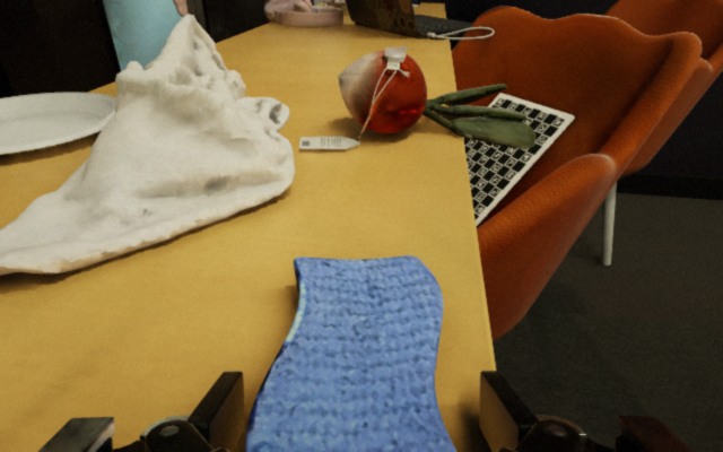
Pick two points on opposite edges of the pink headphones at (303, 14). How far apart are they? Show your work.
Physical size ≈ 20.4 cm
Edges: (264, 14), (343, 14)
Size in the image = 343 - 264 = 79 px
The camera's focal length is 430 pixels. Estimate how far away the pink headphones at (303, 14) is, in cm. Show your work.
Distance from the camera = focal length * physical size / size in the image = 430 * 20.4 / 79 = 111.0 cm
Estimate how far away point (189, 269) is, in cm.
23.4
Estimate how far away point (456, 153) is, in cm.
37.8
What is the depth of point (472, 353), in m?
0.186
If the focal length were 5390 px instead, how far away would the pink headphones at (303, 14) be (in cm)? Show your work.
Distance from the camera = focal length * physical size / size in the image = 5390 * 20.4 / 79 = 1391.8 cm
